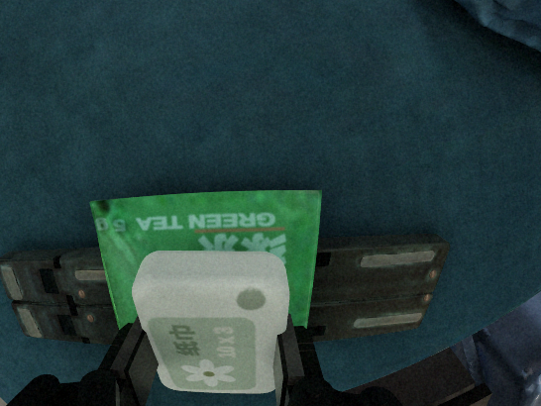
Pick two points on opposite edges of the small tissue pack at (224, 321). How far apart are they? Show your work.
True span ≈ 5.2 cm
Opposite edges: (139, 321), (287, 321)
Apparent span = 287 - 139 = 148 px
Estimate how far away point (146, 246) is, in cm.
12.5
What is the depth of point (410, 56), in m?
0.113
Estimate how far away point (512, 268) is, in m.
0.163
